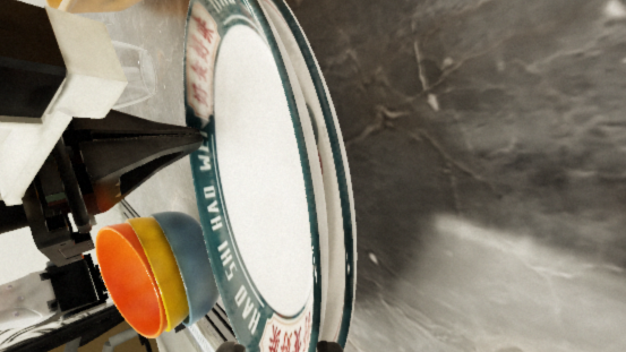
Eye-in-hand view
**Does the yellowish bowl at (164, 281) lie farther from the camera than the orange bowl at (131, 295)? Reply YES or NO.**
NO.

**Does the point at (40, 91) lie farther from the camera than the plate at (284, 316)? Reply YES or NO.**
NO.

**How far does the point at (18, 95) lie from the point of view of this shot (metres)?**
0.111

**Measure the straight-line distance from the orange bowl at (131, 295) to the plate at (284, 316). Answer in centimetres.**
25.9

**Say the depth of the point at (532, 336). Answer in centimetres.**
10.6

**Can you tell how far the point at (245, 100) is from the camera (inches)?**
7.0

